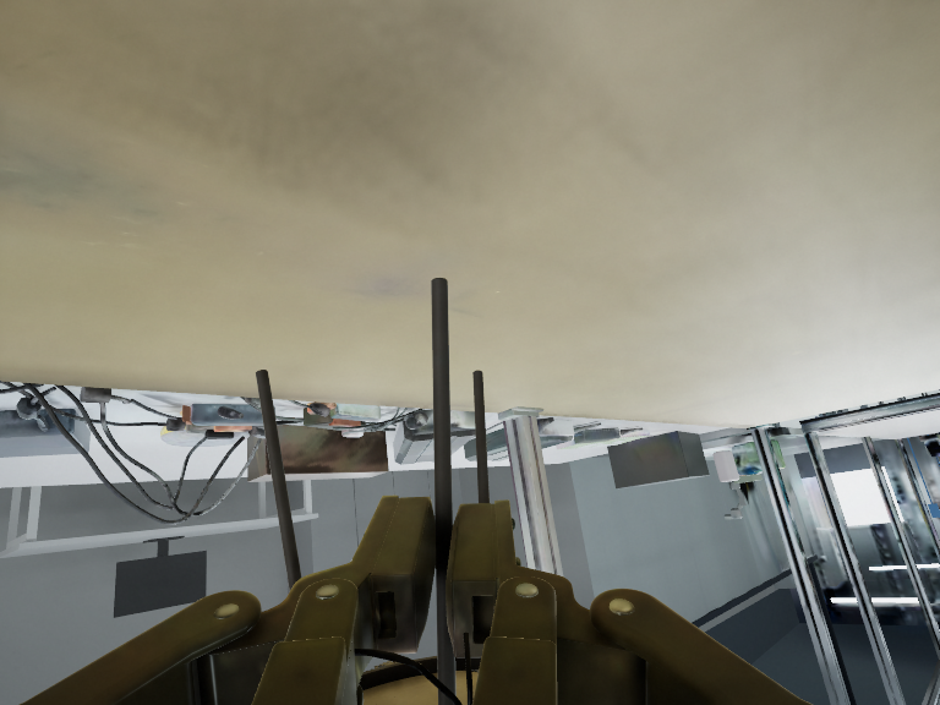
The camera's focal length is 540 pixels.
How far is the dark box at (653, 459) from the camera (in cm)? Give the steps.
Real span: about 30.9 cm
Opposite edges: (610, 467), (703, 451)
Span in pixels = sqrt((703 - 610)^2 + (467 - 451)^2) = 94 px
Distance = focal length * real span / span in pixels = 540 * 30.9 / 94 = 177.5 cm
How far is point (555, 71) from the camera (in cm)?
21.5
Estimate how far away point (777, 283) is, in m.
0.484
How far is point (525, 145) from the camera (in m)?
0.255
